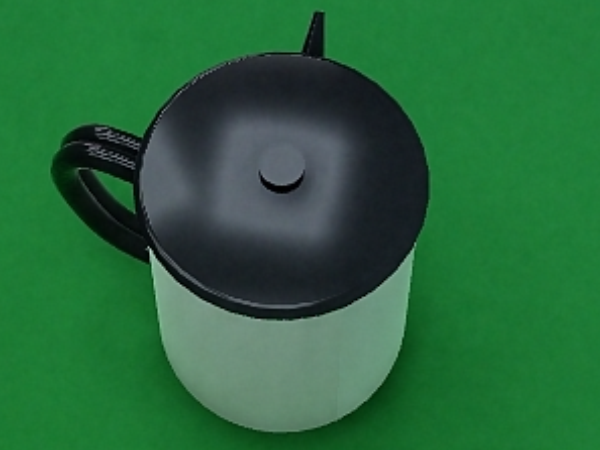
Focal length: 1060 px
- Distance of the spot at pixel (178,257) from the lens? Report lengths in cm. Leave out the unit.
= 26.8
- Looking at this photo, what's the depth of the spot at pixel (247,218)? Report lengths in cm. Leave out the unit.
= 27.2
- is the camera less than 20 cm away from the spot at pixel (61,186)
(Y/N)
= N
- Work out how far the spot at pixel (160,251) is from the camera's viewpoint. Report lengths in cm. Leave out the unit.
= 27.0
